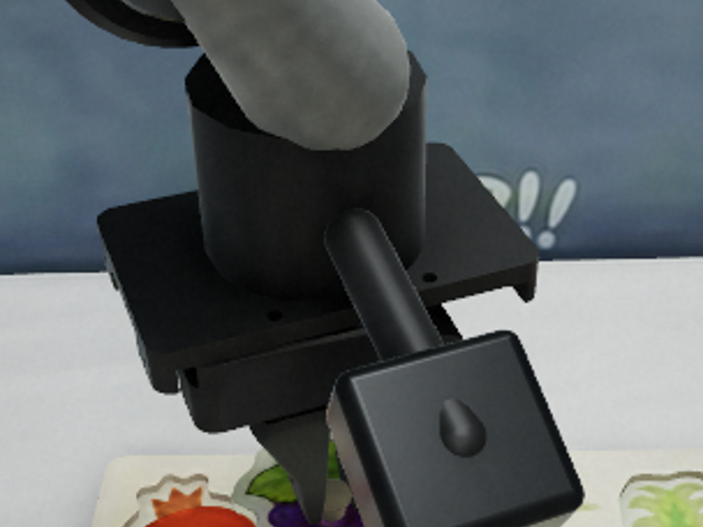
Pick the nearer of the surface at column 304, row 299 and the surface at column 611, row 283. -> the surface at column 304, row 299
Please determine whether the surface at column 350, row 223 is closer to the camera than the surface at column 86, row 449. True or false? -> true
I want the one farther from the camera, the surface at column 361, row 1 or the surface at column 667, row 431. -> the surface at column 667, row 431
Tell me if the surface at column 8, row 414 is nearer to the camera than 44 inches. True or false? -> true
